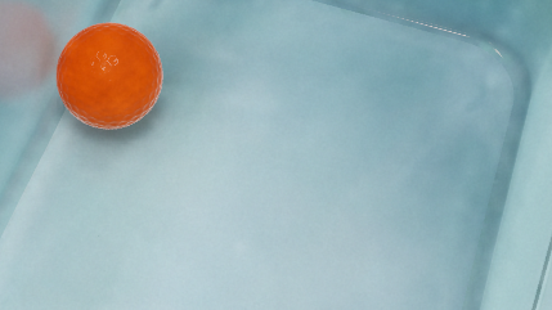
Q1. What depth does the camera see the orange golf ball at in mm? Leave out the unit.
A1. 543

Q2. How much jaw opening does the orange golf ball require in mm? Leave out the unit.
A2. 42

